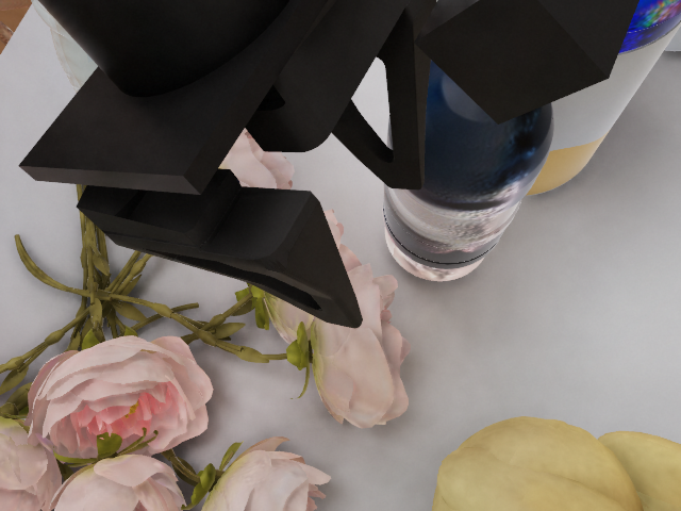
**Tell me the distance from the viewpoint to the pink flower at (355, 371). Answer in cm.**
35.4 cm

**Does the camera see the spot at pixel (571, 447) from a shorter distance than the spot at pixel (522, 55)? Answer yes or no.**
no

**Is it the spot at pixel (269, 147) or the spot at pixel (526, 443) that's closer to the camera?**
the spot at pixel (269, 147)

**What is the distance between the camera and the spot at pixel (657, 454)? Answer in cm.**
33.7 cm

